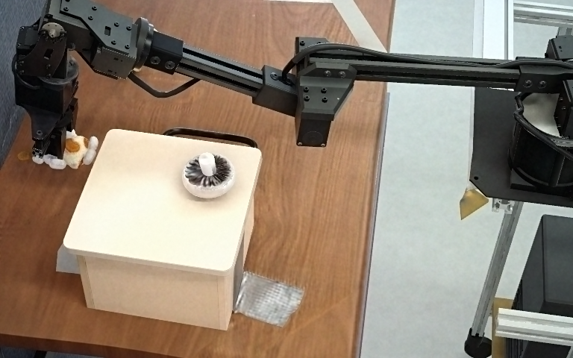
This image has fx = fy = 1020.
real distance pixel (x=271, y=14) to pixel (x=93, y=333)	19.6 in
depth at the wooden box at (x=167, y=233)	35.7 in
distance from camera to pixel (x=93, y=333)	37.7 in
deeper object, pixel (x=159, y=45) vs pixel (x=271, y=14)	Pixel (x=271, y=14)
